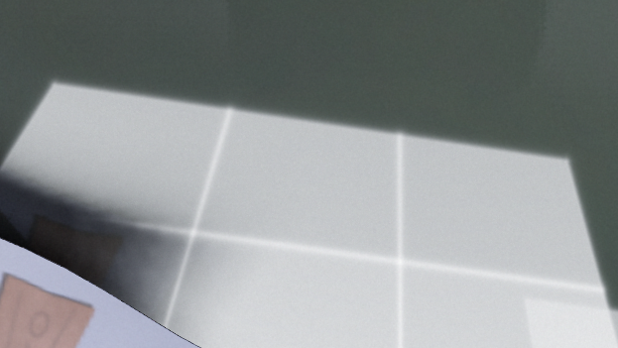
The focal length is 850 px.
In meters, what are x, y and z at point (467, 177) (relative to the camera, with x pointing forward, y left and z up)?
(0.150, -0.028, -0.001)

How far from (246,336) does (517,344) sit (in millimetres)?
57

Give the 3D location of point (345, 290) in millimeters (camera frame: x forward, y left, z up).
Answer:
(168, -7, -23)

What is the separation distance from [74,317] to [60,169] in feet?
0.096

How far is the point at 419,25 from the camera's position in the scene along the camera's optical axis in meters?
0.134

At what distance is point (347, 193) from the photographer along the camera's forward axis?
154 mm

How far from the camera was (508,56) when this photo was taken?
0.446 feet

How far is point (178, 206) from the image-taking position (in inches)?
6.28

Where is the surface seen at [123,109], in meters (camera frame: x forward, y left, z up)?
(0.148, 0.032, 0.011)

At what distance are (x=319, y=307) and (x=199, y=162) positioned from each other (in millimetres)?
41

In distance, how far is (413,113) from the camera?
0.471 feet

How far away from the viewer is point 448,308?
0.169 metres

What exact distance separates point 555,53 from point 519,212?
0.032 metres

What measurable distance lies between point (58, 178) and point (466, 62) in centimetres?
7.7

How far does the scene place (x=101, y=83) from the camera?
0.477 ft

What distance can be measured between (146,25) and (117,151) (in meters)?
0.026

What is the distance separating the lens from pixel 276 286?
169mm

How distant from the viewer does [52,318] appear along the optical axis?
165 mm
